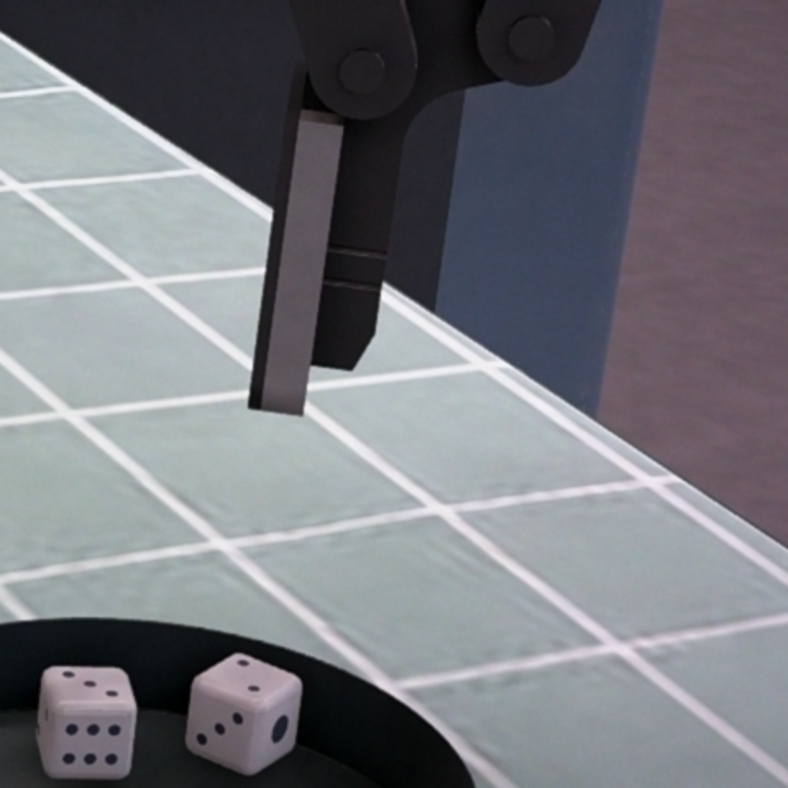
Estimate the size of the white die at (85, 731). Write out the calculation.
Physical size ≈ 1.4 cm
Opposite edges: (84, 778), (88, 668)
Apparent size = sqrt((88 - 84)^2 + (778 - 668)^2) = 110 px
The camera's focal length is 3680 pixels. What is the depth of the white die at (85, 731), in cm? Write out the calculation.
Distance = focal length * physical size / apparent size = 3680 * 1.4 / 110 = 46.8 cm
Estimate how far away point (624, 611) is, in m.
0.542
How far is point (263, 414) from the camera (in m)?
0.595
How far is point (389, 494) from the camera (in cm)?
57.1
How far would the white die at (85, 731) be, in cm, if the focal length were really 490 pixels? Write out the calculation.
Distance = focal length * physical size / apparent size = 490 * 1.4 / 110 = 6.2 cm
